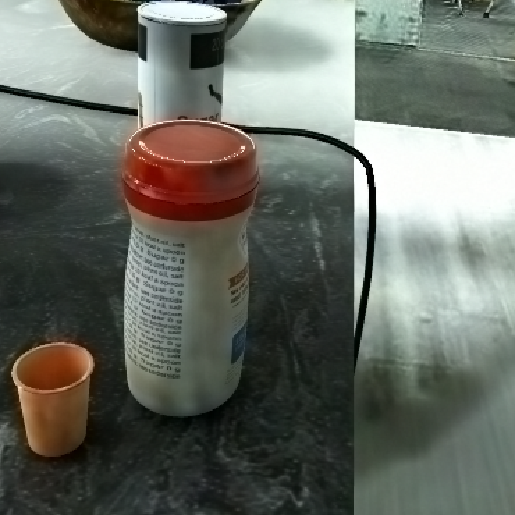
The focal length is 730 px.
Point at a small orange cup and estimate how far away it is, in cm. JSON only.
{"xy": [41, 384], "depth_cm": 42.5}
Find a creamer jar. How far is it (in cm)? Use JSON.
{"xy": [189, 368], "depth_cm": 43.0}
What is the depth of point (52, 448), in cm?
40.9
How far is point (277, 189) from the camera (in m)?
0.758
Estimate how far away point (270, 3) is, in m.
1.576
